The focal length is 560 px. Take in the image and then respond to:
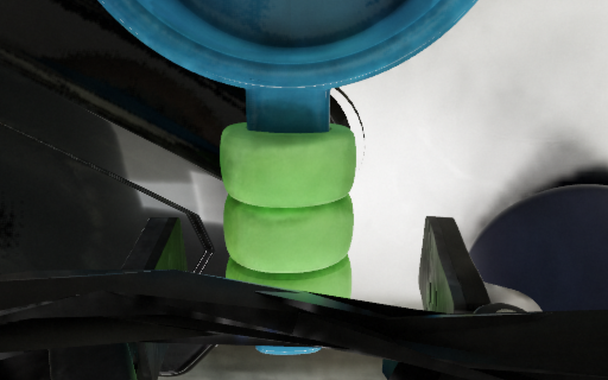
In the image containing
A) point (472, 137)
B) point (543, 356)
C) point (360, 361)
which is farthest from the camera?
point (360, 361)

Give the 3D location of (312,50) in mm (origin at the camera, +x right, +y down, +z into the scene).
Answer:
(3, -41, 164)

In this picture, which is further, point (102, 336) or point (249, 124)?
point (249, 124)

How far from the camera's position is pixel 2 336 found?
0.069 metres

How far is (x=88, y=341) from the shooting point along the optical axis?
0.233ft

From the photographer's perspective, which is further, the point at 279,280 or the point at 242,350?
the point at 242,350

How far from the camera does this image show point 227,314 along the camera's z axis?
0.070 metres

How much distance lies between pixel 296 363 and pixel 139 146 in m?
0.175

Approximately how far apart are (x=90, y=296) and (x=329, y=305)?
2.9 centimetres

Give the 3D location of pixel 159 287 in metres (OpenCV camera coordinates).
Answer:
(-0.018, 0.012, 0.068)

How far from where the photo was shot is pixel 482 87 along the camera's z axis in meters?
0.204

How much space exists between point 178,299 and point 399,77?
0.511ft

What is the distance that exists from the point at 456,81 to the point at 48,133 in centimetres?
13.8

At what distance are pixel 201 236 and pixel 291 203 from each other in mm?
62

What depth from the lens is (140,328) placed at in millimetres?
73

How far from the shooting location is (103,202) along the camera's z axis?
18.4 centimetres

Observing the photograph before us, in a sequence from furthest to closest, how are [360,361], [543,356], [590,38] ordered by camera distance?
1. [360,361]
2. [590,38]
3. [543,356]

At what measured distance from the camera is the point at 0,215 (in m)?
0.189

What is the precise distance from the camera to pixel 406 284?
0.262 m

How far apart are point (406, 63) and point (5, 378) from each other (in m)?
0.158

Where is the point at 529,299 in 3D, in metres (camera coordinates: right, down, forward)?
(0.047, 0.023, 0.114)

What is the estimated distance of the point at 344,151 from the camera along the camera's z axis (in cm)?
14.2

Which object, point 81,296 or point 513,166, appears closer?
point 81,296
